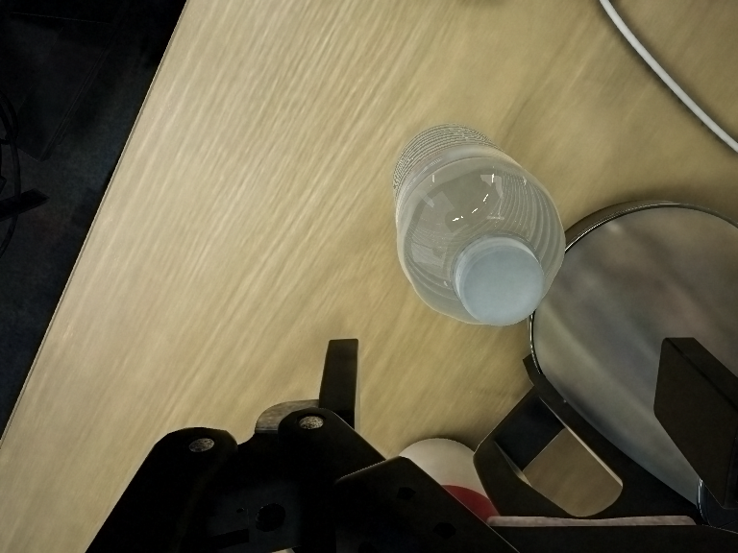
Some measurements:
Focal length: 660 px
### the depth at the point at 556,119? Reply in plain English.
Looks like 15 inches.

### How far from the camera would you say the white cable at 655,66 is? Reply in plain English.
It's 14 inches away.

### Does the point at 613,166 lie farther from the camera than the point at 641,540?
yep

### How much distance separates the camera from the point at 660,36? Reply in plain English.
About 14 inches from the camera.

### Which of the point at 101,473 and the point at 690,540 is at the front, depth-wise? Reply in plain English.
The point at 690,540 is in front.

### I'd like the distance from the camera to the point at 244,132. Reply in plain English.
I'd estimate 15 inches.

### Quick check: how far is the point at 244,132 from the point at 660,36? Reply in plain English.
Straight line: 9 inches.

### The point at 690,540 and the white cable at 655,66: distance? Reply in plain English.
roughly 13 inches

